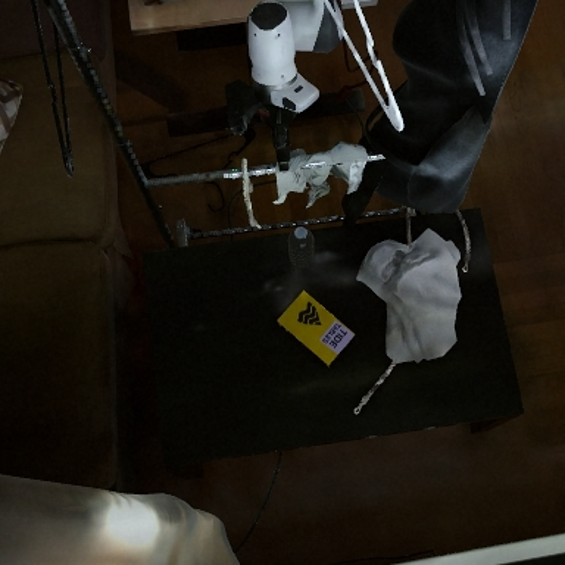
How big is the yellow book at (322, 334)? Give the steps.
Physical size ≈ 17.7 cm
Edges: (289, 306), (342, 351)
Size in the image = sqrt((342 - 289)^2 + (351 - 306)^2) = 70 px
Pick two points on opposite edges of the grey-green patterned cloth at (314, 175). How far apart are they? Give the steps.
Physical size ≈ 19.6 cm
Edges: (276, 182), (364, 167)
Size in the image = sqrt((364 - 276)^2 + (182 - 167)^2) = 89 px
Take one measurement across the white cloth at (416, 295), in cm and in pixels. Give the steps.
Physical size ≈ 30.9 cm
Edges: (402, 244), (433, 358)
Size in the image = sqrt((433 - 402)^2 + (358 - 244)^2) = 118 px
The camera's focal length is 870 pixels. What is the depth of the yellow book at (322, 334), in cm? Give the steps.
Depth = focal length * physical size / size in the image = 870 * 17.7 / 70 = 220.0 cm
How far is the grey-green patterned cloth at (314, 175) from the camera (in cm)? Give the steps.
Depth = focal length * physical size / size in the image = 870 * 19.6 / 89 = 191.6 cm
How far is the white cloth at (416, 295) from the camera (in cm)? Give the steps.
Depth = focal length * physical size / size in the image = 870 * 30.9 / 118 = 227.8 cm
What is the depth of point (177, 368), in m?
2.187
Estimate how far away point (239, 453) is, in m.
2.135
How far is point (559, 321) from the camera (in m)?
2.718
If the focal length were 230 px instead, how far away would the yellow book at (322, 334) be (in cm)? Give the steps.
Depth = focal length * physical size / size in the image = 230 * 17.7 / 70 = 58.2 cm
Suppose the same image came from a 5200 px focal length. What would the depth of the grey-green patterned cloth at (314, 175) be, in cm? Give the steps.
Depth = focal length * physical size / size in the image = 5200 * 19.6 / 89 = 1145.2 cm
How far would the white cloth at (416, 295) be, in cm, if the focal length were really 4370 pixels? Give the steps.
Depth = focal length * physical size / size in the image = 4370 * 30.9 / 118 = 1144.3 cm
